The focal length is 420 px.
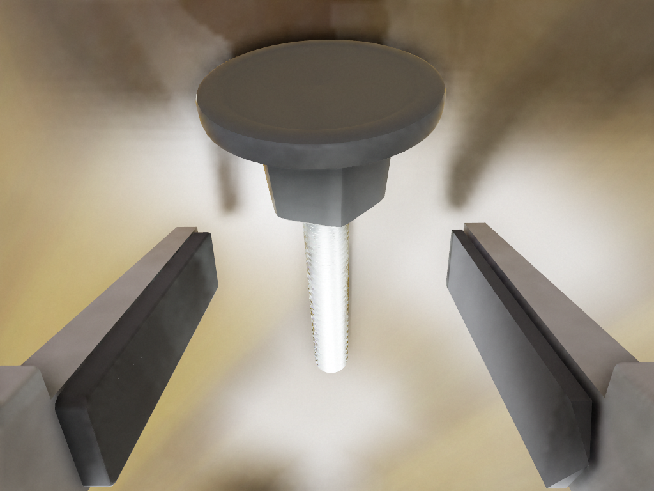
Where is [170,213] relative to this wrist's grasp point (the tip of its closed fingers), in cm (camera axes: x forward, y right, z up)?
(2.0, -3.9, 1.0)

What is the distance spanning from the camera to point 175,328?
63 millimetres

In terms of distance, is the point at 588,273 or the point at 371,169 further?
the point at 588,273

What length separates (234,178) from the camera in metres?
0.10

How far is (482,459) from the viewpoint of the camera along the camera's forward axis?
0.15m

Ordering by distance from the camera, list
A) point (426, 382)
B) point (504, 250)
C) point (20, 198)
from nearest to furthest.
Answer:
point (504, 250) → point (20, 198) → point (426, 382)

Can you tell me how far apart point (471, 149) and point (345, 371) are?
0.251ft

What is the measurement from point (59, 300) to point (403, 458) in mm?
127

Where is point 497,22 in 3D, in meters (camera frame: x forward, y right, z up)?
(0.080, 0.033, 0.043)

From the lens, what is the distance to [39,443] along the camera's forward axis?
0.126 ft

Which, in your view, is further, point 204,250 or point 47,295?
point 47,295

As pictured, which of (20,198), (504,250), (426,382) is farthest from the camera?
(426,382)

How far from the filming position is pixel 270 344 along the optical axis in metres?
0.12

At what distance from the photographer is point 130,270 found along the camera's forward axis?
0.07m

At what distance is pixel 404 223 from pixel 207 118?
0.06m

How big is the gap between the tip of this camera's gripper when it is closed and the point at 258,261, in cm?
3.3

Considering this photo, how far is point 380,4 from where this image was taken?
0.08 m

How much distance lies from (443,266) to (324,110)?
0.208ft

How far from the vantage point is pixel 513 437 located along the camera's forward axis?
0.15 metres

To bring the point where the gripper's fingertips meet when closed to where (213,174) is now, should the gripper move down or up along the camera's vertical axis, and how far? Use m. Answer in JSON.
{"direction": "up", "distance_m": 0.019}

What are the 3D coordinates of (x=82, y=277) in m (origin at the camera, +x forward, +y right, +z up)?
(0.113, -0.066, -0.009)

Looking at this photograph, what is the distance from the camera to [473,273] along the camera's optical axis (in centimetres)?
6.7

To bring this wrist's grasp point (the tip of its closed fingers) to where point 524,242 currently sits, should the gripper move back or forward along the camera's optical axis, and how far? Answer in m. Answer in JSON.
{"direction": "forward", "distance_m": 0.022}

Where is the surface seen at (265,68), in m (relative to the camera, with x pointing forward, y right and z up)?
(0.072, -0.011, 0.031)

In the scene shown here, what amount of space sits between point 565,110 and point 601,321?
0.212ft

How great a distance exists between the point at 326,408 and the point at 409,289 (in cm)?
5.6

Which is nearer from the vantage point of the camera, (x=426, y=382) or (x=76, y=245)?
(x=76, y=245)
